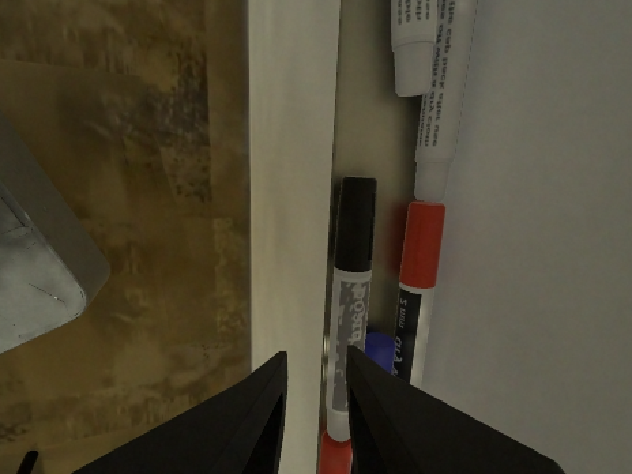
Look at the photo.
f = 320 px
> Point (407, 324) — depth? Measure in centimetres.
Depth: 16.1 centimetres.
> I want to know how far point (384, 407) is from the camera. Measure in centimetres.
That's 5.6 centimetres.
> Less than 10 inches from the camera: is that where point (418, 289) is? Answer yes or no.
yes
